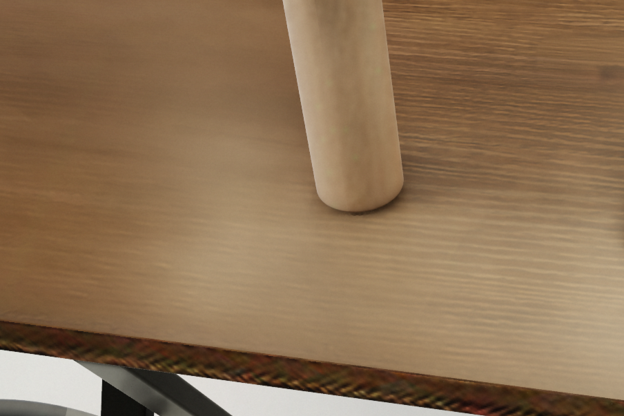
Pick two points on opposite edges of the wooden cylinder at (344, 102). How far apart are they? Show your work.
Actual size ~ 2.9 cm
Endpoints: (302, 108), (393, 97)
Size in the image = sqrt((393 - 302)**2 + (108 - 97)**2) = 92 px
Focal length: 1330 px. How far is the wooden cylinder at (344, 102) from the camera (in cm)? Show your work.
Distance = focal length * actual size / size in the image = 1330 * 2.9 / 92 = 41.9 cm
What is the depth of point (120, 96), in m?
0.498
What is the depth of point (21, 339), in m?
0.415
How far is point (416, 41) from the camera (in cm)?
51.0
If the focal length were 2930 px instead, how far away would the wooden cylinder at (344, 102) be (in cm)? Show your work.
Distance = focal length * actual size / size in the image = 2930 * 2.9 / 92 = 92.4 cm
